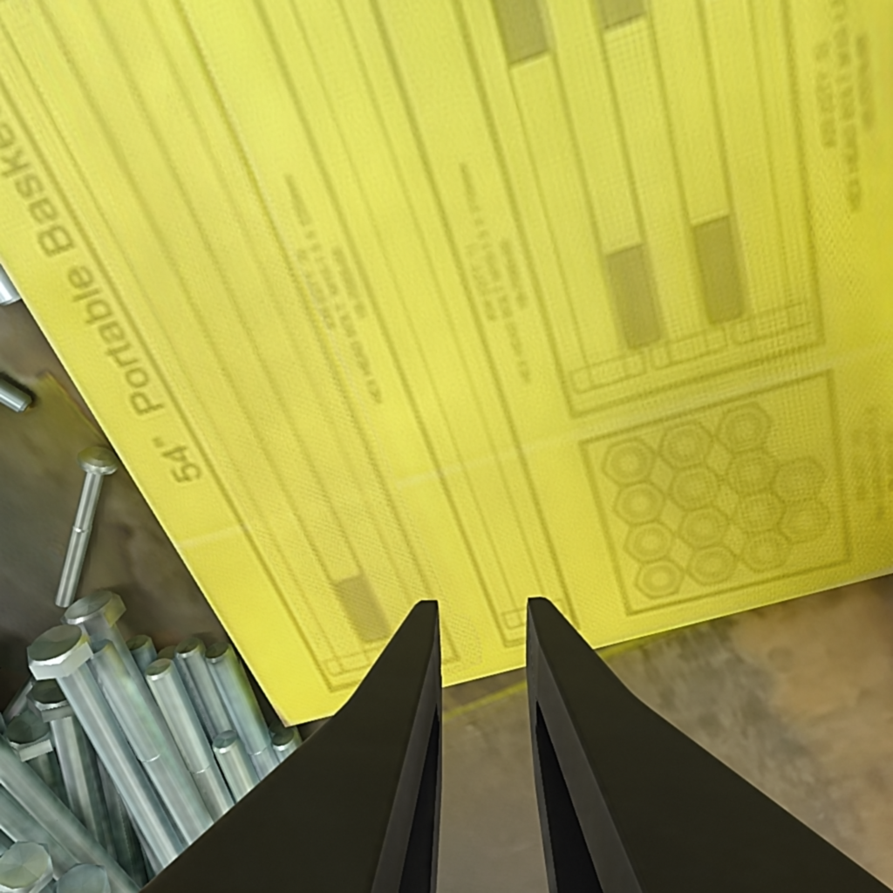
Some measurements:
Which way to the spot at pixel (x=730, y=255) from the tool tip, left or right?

right

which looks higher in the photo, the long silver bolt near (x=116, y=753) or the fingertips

the fingertips

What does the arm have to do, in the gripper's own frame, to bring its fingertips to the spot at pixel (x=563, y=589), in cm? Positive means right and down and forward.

[+3.0, +7.2, +9.9]

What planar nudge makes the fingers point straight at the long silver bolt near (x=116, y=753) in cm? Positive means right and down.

[-11.3, +12.3]

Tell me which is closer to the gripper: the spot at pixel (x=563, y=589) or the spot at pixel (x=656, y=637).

spot at pixel (x=563, y=589)

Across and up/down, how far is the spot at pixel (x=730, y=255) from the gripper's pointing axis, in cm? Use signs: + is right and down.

[+6.4, -3.2]

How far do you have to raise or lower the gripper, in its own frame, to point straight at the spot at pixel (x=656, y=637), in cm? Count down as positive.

+10.0

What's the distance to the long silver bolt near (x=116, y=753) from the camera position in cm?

24.1

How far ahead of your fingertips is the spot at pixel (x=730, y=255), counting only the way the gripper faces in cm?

10.1

